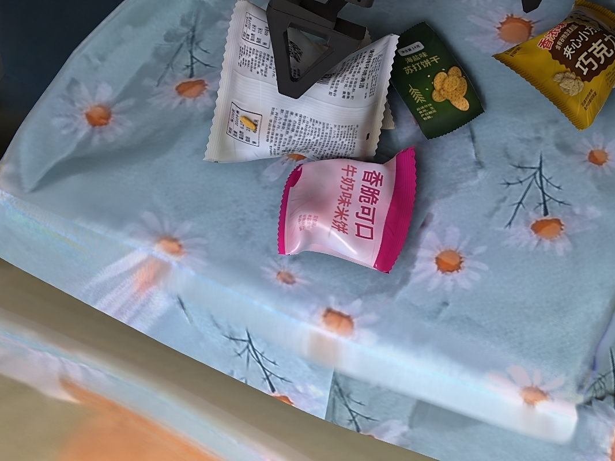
How far back from the lens is the surface at column 313, row 430? -> 1.79 meters or so.
How far apart are the surface at column 360, row 50 and the dark green cracker packet at column 413, row 72 in real space, point to point? -> Roughly 0.09 meters in a straight line.
How much distance lies between the gold snack bag at column 557, row 70 and the surface at column 270, row 119, point to point? -> About 0.21 meters apart.
What's the 3D distance the surface at column 289, row 85 to the surface at column 48, row 413? -> Around 0.32 meters, point to point.
Work out how far the dark green cracker packet at column 413, row 72 is from the camera's viewpoint. -> Estimated at 1.79 meters.
What's the camera depth reading for the gold snack bag at column 557, row 70? -> 1.74 meters from the camera.
How far is the surface at column 48, row 413 from me, looking through this camera? -> Approximately 1.79 meters.
